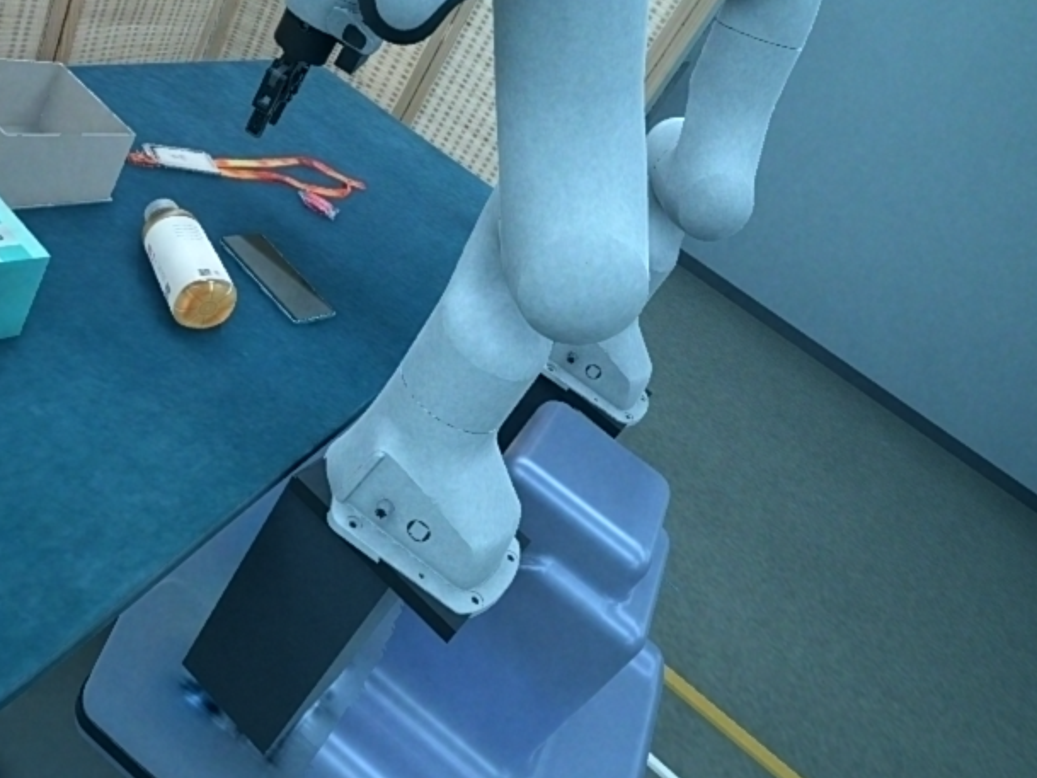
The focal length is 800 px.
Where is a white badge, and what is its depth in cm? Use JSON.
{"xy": [157, 155], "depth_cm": 111.9}
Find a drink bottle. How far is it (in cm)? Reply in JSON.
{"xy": [201, 271], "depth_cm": 85.1}
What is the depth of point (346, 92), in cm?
173.7
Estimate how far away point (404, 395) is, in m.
0.717
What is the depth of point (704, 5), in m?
1.700
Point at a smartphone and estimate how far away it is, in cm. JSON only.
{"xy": [246, 251], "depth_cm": 102.8}
